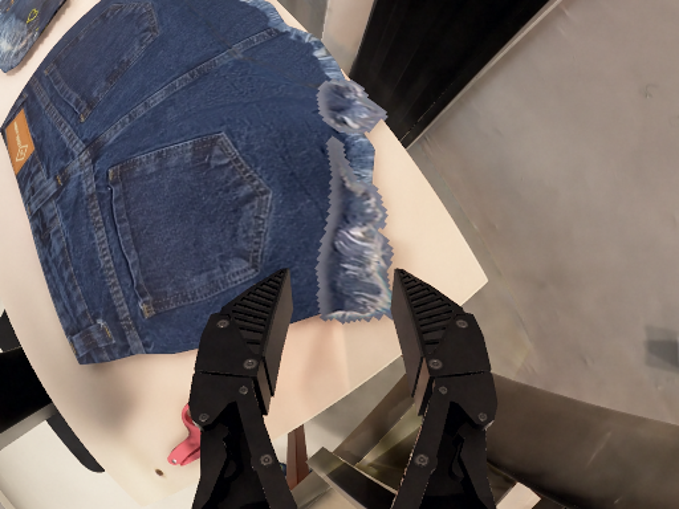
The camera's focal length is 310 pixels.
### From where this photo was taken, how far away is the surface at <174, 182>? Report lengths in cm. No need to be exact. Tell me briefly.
The surface at <174, 182> is at a depth of 21 cm.

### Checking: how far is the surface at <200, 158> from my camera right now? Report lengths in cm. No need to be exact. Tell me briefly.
The surface at <200, 158> sits 21 cm from the camera.

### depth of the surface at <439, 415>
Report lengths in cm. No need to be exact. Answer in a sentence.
From where the picture was taken, the surface at <439, 415> is about 8 cm away.

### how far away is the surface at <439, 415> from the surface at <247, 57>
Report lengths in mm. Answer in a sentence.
The segment joining the surface at <247, 57> and the surface at <439, 415> has a length of 280 mm.

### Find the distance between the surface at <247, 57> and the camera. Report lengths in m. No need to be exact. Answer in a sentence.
The surface at <247, 57> appears at a camera distance of 0.22 m.

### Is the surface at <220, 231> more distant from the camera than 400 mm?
nope

